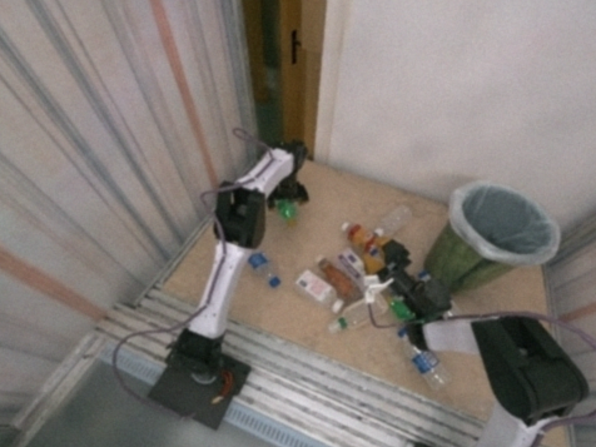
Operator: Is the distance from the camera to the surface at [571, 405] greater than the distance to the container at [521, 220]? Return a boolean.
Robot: False
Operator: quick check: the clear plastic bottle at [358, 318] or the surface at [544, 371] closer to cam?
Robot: The surface at [544, 371].
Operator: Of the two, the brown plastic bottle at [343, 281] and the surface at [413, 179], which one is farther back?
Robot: The surface at [413, 179].
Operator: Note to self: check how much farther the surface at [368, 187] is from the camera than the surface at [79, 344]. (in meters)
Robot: 0.362 m.
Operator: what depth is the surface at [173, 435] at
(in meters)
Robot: 0.569 m.
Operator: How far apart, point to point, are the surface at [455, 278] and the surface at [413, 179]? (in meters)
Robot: 0.433 m.
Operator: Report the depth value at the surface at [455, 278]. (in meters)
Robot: 0.698 m.
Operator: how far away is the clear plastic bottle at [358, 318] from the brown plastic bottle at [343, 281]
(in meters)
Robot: 0.110 m.
